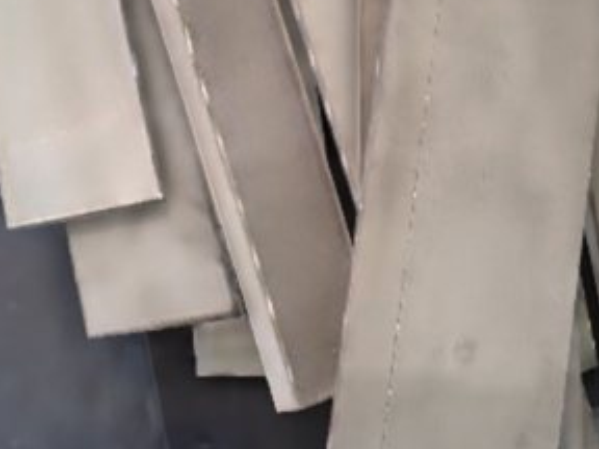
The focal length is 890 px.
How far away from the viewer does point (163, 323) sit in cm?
35.6

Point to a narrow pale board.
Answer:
(219, 86)

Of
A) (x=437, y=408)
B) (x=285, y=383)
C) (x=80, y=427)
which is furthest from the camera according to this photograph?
(x=80, y=427)

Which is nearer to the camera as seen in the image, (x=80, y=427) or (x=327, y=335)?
(x=327, y=335)

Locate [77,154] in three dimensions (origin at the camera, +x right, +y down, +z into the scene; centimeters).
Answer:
(-8.8, -2.8, 35.2)

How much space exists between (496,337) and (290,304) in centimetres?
8.0

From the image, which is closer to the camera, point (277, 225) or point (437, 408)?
point (437, 408)

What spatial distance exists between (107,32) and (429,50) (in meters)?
0.127

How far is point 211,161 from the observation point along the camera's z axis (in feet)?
1.174

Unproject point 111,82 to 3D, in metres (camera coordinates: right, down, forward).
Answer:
(-0.075, -0.057, 0.356)

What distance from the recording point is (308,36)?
0.367 m

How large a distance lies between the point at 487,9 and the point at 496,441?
0.516 feet

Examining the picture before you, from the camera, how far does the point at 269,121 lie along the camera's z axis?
0.369 metres

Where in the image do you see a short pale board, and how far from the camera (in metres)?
(96,129), 0.353 metres

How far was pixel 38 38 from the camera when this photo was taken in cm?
35.7

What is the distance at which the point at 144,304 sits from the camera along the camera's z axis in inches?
14.06

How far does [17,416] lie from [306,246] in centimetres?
15.6

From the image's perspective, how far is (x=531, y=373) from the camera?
32.3 centimetres

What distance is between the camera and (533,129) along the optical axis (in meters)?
0.333
